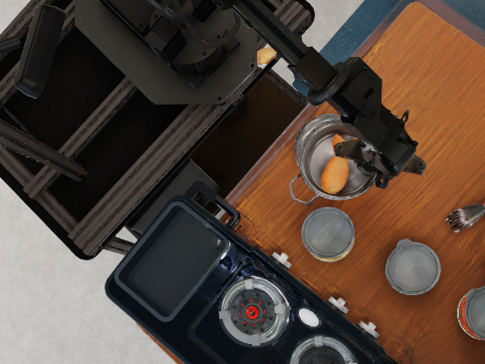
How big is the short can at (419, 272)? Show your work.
Physical span ≈ 6.6 cm
Edges: (388, 256), (437, 281)
Span in the image = √((437 − 388)² + (281 − 256)²) = 55 px
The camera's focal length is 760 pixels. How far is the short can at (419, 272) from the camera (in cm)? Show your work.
Depth = focal length × physical span ÷ span in the image = 760 × 6.6 ÷ 55 = 91.2 cm
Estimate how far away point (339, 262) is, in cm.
100.3
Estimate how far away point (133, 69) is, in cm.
106.8
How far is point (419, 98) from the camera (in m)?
1.003
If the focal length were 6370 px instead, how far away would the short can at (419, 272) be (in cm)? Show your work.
Depth = focal length × physical span ÷ span in the image = 6370 × 6.6 ÷ 55 = 764.4 cm
